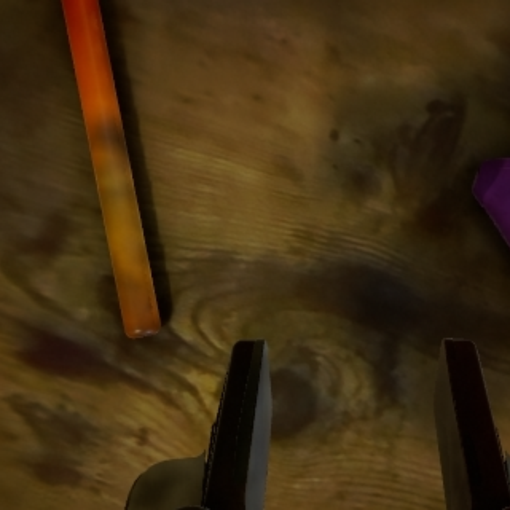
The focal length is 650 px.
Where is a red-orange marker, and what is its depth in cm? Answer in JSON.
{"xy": [115, 184], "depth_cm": 21.9}
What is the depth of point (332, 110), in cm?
24.2
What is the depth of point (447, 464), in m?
0.121
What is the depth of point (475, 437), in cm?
10.7
